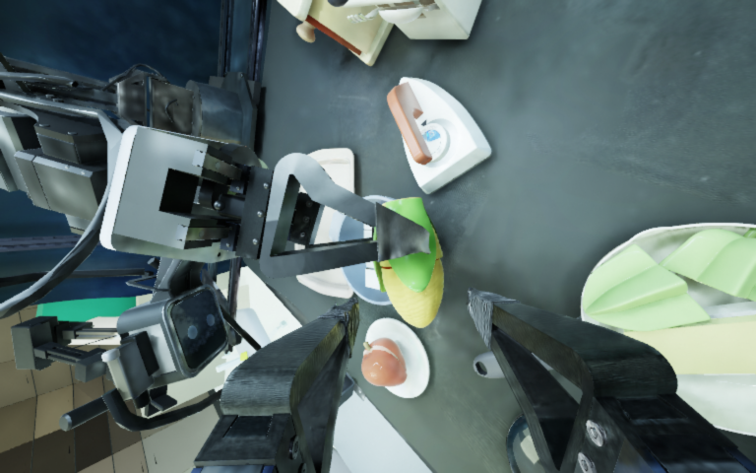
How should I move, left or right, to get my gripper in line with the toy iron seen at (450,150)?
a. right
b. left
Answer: a
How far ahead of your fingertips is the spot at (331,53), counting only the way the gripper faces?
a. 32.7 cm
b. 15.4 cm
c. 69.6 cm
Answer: a
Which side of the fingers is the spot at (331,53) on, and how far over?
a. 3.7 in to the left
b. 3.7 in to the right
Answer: a
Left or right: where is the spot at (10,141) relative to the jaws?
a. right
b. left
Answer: b
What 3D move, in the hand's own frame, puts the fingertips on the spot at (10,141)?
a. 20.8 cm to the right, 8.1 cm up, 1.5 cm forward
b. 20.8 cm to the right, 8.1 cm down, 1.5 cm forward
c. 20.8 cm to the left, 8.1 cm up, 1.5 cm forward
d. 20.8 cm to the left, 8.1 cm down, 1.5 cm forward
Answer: c
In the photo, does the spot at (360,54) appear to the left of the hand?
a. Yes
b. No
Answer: a
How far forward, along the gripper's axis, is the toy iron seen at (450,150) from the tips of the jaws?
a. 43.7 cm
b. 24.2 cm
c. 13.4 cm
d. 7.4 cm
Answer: c
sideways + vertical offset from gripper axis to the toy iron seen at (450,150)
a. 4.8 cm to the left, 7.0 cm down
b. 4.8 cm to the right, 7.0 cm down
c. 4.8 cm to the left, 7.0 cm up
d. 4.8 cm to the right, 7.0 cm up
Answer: d
